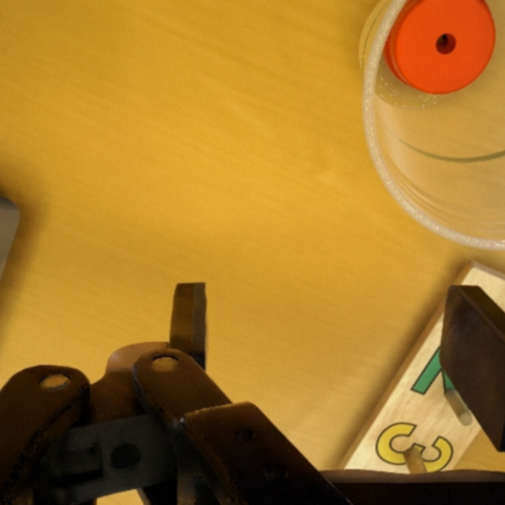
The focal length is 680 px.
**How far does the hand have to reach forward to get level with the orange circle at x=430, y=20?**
112 millimeters

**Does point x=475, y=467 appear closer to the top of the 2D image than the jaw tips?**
No

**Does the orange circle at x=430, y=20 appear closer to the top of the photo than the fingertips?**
Yes

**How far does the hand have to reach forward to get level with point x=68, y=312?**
150 millimeters

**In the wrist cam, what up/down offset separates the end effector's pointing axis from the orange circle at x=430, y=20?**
Up: 65 millimeters

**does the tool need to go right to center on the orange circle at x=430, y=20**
Yes

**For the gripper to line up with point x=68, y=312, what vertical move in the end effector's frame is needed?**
Down: 72 millimeters

